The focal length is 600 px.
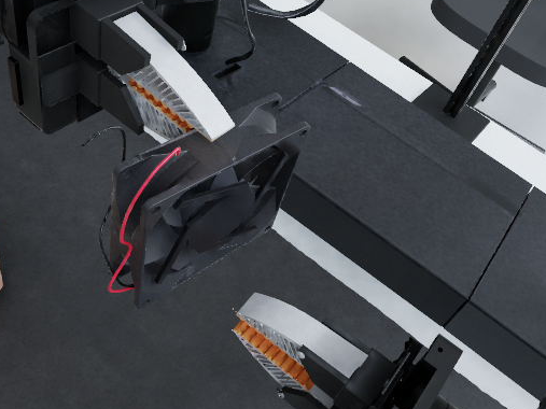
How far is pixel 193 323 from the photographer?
0.512 metres

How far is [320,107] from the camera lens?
68.1 centimetres

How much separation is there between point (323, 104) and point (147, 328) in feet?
1.078

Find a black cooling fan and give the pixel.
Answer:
(200, 197)

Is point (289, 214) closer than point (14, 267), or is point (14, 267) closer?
point (14, 267)

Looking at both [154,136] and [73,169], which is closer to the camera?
[73,169]

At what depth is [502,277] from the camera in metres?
0.580

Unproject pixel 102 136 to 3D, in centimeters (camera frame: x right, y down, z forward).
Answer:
(-17.5, -7.1, 62.5)

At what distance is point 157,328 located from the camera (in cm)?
50.1

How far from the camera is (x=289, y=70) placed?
711 millimetres

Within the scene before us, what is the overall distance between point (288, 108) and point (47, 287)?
0.314 meters

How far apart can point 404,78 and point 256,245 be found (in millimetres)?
418

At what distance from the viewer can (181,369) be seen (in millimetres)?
483

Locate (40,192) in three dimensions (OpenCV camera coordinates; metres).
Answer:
(-0.214, -0.011, 0.560)

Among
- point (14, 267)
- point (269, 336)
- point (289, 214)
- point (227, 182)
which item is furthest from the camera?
point (289, 214)

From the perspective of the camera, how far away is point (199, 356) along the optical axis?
19.45 inches

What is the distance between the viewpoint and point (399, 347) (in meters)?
0.548

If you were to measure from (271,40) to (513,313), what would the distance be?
426 millimetres
